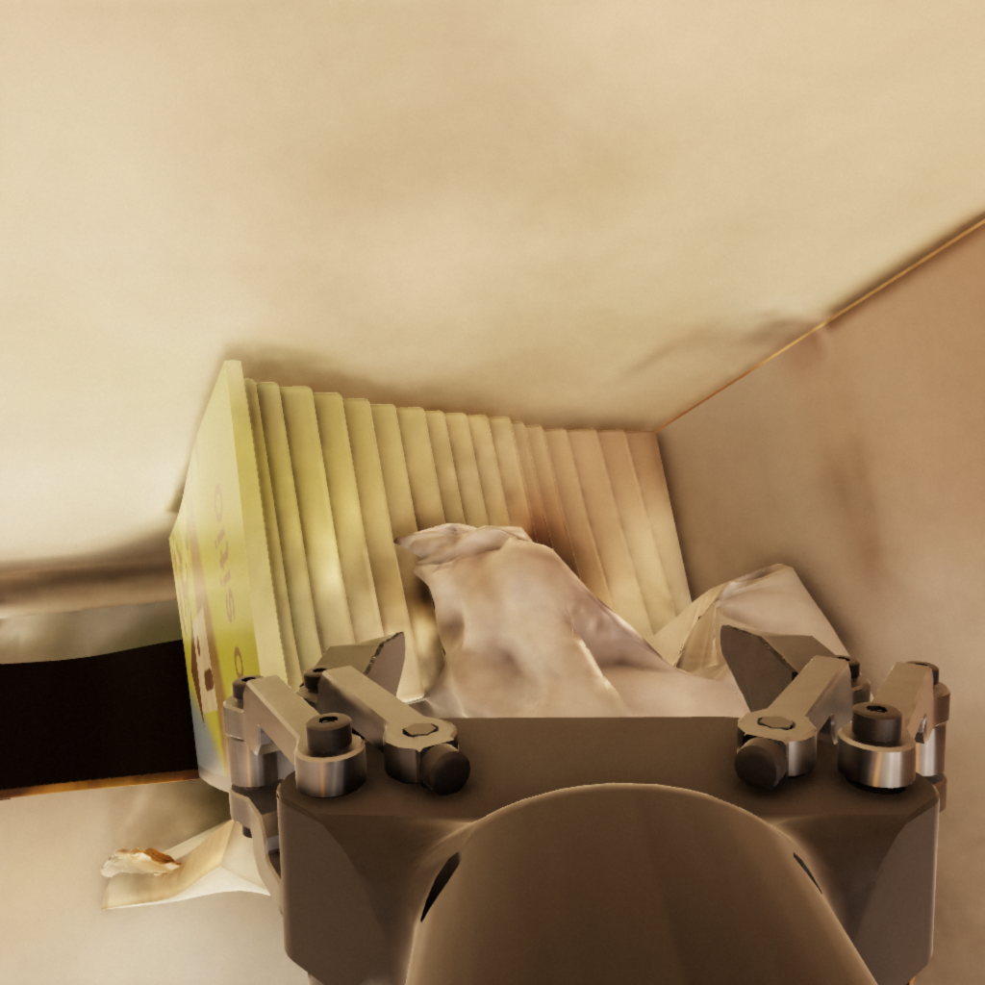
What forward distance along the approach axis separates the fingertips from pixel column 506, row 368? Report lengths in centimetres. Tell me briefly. About 9.2 cm along the axis.
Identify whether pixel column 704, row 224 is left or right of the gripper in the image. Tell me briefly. Hmm, right.
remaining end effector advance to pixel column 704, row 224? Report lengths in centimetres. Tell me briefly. 1.9 cm along the approach axis.
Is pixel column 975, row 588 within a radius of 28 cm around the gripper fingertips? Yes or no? Yes.
